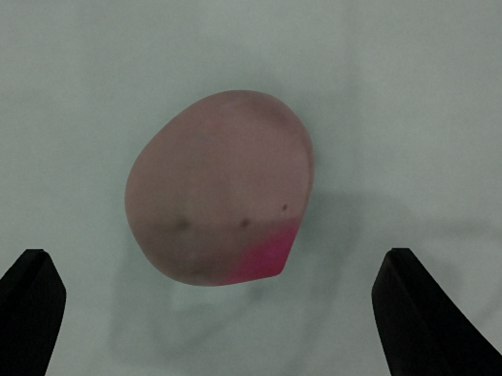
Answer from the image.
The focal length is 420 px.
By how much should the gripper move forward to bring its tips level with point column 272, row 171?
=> 1.4 centimetres
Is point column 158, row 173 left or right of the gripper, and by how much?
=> left by 1.6 centimetres
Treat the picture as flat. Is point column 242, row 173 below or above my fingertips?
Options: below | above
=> above
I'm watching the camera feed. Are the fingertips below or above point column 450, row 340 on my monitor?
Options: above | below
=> above
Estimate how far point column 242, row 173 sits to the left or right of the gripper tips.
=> right by 0.6 centimetres
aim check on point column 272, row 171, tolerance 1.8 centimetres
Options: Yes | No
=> No
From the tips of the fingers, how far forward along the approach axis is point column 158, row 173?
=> 1.4 centimetres
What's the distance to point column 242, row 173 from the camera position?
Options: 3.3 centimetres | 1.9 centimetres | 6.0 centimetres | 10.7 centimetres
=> 10.7 centimetres
